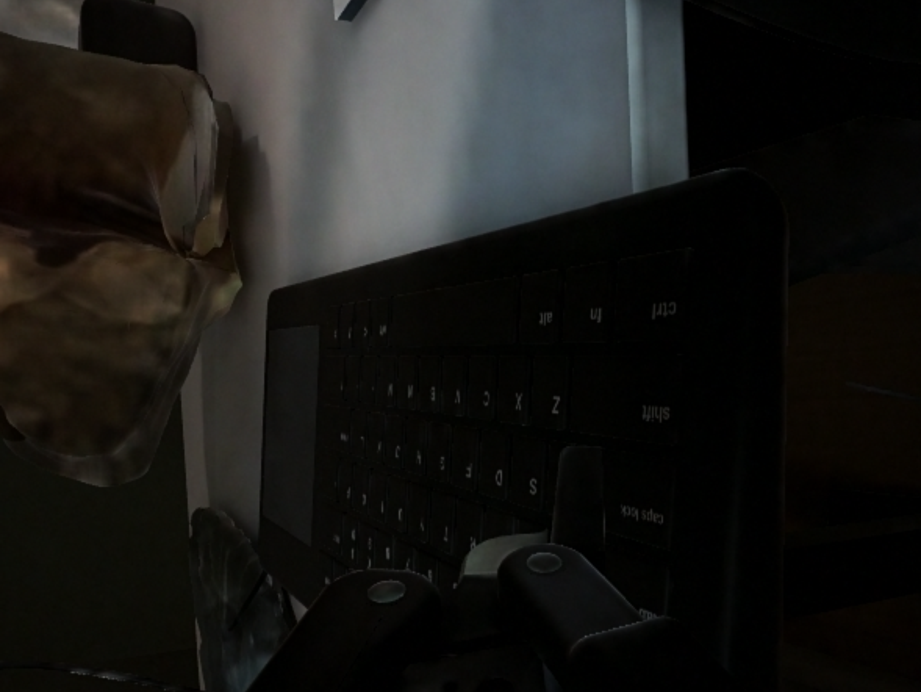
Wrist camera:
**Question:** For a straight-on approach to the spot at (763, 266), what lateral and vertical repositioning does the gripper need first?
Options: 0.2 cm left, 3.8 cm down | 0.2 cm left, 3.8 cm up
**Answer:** 0.2 cm left, 3.8 cm up

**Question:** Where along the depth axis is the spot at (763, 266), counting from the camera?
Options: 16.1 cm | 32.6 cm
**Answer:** 16.1 cm

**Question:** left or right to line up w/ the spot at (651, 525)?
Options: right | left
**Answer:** left

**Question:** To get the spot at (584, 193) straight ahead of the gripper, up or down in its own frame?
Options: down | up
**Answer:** up

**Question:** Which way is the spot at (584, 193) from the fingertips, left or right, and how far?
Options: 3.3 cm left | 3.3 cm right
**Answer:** 3.3 cm left

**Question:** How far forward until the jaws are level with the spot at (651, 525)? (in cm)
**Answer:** 0.7 cm

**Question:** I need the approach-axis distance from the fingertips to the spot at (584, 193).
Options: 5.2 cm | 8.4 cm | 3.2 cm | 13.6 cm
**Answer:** 8.4 cm

